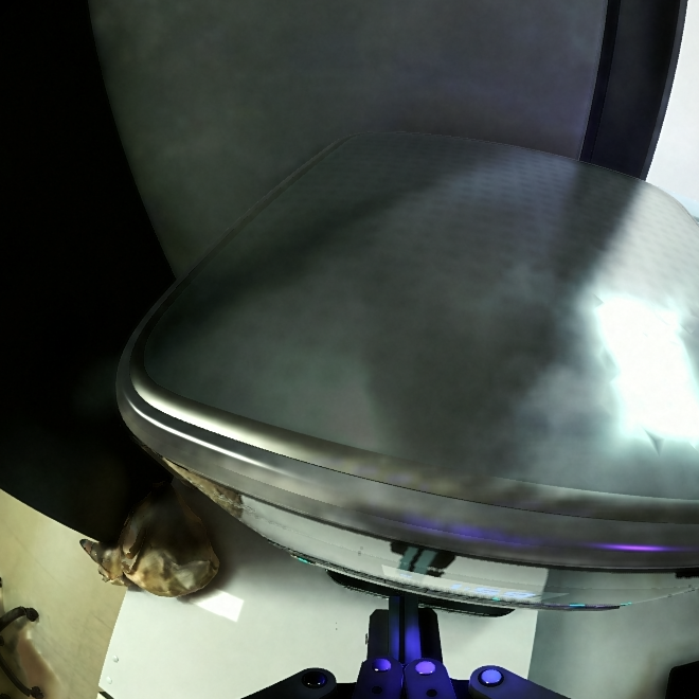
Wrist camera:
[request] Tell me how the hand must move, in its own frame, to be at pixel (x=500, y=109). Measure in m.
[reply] right: 0.066 m / up: 0.267 m / forward: 0.073 m
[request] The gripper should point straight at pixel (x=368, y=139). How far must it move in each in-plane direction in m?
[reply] left: 0.018 m / up: 0.217 m
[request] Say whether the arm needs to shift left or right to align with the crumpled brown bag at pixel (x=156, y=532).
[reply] left
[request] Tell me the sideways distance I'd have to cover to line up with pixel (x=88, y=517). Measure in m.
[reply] left: 0.344 m
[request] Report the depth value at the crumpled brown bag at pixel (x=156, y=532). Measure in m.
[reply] 0.302 m
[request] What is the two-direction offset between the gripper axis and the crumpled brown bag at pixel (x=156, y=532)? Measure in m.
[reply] left: 0.266 m / down: 0.086 m
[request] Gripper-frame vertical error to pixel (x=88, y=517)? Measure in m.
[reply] down: 0.073 m
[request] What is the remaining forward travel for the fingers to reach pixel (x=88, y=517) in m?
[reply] 0.150 m
